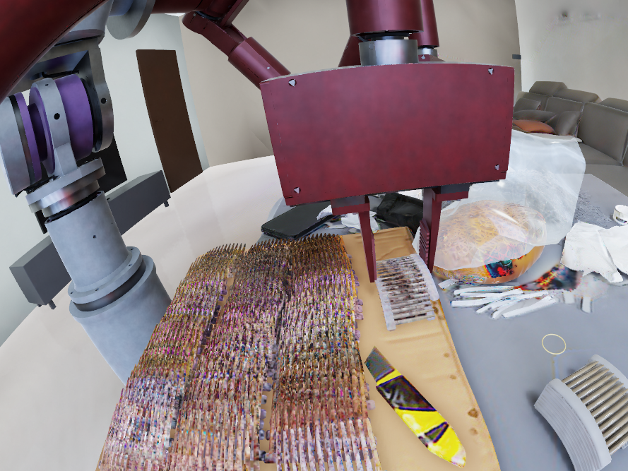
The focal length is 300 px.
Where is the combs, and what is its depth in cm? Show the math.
Location: (309, 320)
Endpoints: (278, 342), (357, 326)
Span in pixels = √((357 − 278)² + (342 − 326)²) = 81 px
True span ≈ 6.6 cm
Distance = focal length × true span ÷ span in pixels = 300 × 6.6 ÷ 81 = 24.4 cm
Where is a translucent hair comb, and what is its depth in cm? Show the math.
Location: (411, 265)
Endpoints: (380, 285), (431, 275)
Span in pixels = √((431 − 380)² + (285 − 275)²) = 52 px
True span ≈ 4.2 cm
Distance = focal length × true span ÷ span in pixels = 300 × 4.2 ÷ 52 = 24.2 cm
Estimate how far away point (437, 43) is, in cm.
36.8
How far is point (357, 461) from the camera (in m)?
0.139
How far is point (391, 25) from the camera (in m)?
0.137
